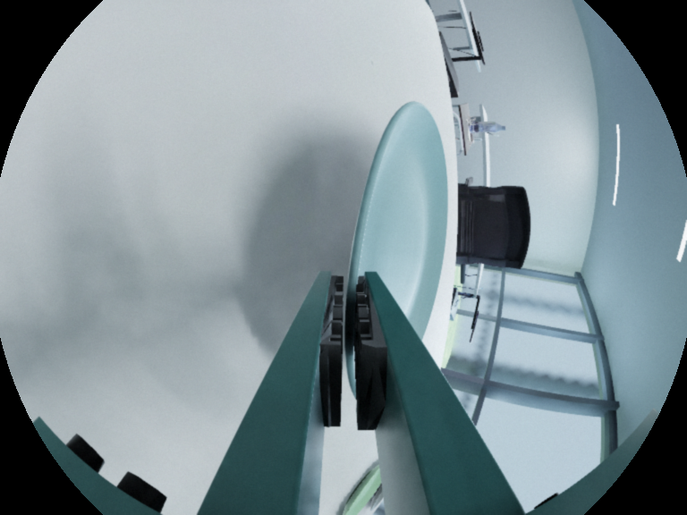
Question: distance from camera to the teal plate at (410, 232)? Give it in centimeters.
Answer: 15.5 cm

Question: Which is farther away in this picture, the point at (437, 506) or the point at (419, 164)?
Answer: The point at (419, 164)

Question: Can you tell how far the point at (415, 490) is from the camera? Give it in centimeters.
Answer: 1.5 cm

